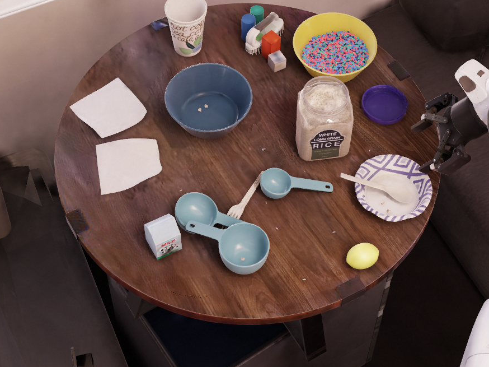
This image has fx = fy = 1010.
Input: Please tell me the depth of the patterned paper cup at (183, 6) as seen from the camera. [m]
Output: Around 2.13 m.
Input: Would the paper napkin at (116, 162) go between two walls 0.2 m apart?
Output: Yes.
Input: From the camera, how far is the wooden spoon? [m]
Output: Around 1.93 m.
